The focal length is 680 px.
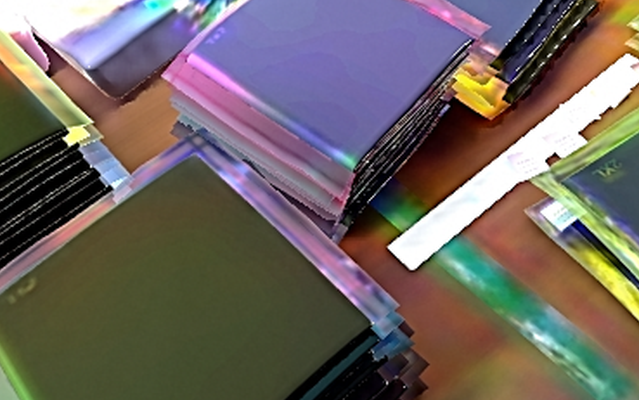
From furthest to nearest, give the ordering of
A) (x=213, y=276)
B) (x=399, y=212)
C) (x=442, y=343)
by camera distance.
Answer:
(x=399, y=212) → (x=442, y=343) → (x=213, y=276)

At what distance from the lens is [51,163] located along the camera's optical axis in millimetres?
796

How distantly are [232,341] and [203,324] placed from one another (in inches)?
1.37

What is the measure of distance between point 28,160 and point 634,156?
2.303 feet

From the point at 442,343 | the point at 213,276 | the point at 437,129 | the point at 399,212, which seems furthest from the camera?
the point at 437,129

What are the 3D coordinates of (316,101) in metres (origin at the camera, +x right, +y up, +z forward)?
(-0.004, 0.112, 0.775)

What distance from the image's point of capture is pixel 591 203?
0.792 meters

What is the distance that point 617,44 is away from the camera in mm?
1008

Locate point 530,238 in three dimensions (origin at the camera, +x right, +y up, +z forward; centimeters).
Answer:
(26.3, -4.8, 84.1)

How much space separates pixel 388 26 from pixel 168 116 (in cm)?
37.6

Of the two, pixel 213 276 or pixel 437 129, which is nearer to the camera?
pixel 213 276

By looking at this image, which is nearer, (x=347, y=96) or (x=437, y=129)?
(x=347, y=96)

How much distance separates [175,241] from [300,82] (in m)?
0.235

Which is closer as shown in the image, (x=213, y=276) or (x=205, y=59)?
(x=213, y=276)

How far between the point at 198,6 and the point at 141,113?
193 millimetres

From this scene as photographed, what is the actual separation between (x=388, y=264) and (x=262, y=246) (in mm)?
215

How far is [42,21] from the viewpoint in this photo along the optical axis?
40.41 inches

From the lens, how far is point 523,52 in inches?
37.64

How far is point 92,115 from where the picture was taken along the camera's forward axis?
1048mm

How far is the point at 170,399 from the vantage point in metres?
0.601

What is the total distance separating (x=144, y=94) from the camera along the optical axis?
41.76 inches

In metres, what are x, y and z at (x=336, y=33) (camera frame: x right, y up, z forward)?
(0.021, 0.202, 0.833)

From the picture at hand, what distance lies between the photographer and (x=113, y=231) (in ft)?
2.340
